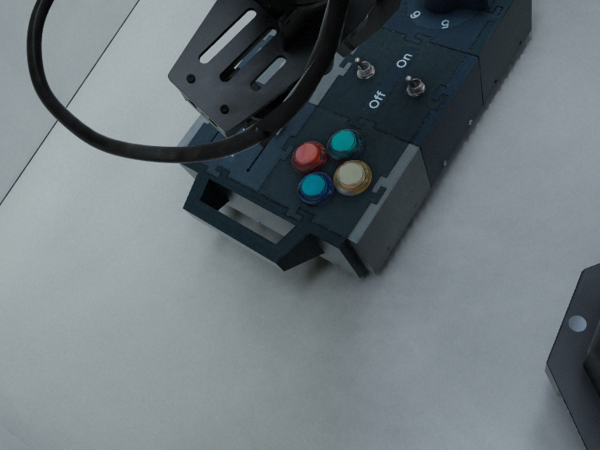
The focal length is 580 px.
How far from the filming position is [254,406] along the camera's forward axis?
0.532m

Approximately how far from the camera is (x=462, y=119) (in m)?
0.542

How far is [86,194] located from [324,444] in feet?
1.375

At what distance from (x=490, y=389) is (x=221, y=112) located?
1.071 feet

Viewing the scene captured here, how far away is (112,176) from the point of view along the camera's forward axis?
0.710 metres

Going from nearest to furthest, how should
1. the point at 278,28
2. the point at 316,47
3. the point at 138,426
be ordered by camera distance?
the point at 316,47, the point at 278,28, the point at 138,426

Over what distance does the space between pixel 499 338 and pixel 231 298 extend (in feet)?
0.845

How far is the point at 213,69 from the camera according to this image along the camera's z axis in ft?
0.978

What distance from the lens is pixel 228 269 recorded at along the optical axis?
0.602 meters

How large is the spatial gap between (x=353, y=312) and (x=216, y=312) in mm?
142

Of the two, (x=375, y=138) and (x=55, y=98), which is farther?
(x=375, y=138)

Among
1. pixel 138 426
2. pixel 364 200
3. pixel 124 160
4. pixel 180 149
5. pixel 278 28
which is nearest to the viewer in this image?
pixel 180 149

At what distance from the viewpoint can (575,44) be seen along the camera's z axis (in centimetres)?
57.9

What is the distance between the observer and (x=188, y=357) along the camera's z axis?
1.886ft

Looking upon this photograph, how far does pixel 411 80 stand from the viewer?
494mm

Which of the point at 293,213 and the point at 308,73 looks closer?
the point at 308,73

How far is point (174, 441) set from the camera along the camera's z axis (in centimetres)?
54.4

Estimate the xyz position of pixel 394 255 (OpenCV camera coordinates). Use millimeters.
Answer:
(89, 29, 549)

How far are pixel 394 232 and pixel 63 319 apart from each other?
14.87 inches

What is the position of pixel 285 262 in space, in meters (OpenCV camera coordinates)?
(-0.012, 0.032, 0.496)

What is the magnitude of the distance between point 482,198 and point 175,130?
0.373m

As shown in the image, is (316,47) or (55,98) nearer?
(316,47)

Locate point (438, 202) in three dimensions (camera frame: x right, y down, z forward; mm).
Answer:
(133, -21, 557)
